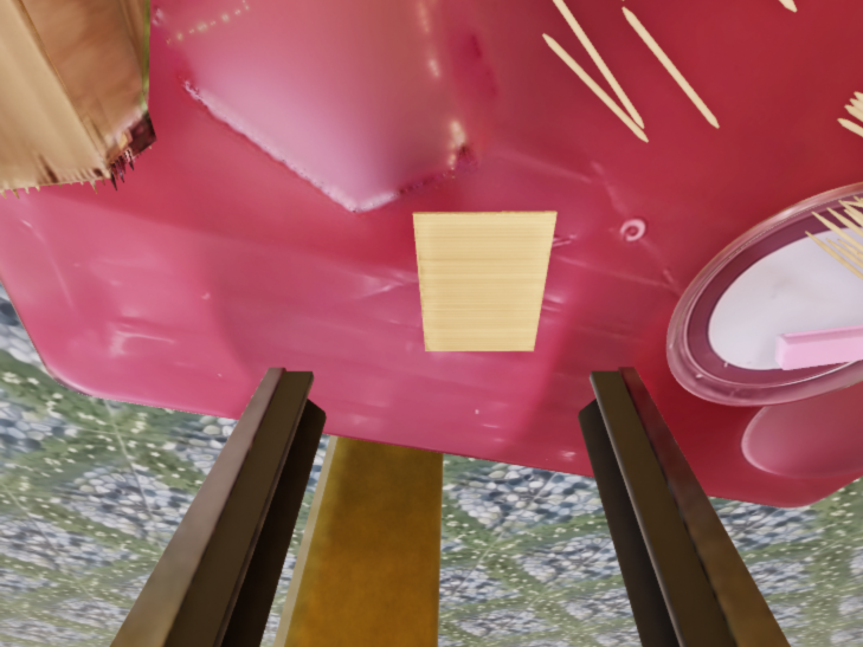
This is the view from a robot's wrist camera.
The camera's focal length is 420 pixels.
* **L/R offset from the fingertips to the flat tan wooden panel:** right by 0.005 meters
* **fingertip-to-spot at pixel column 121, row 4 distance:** 0.165 meters
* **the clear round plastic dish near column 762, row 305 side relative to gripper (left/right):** right
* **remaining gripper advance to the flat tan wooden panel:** 0.090 meters
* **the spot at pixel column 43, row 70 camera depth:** 0.119 meters
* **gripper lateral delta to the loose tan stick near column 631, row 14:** right by 0.062 meters
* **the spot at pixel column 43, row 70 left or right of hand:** left
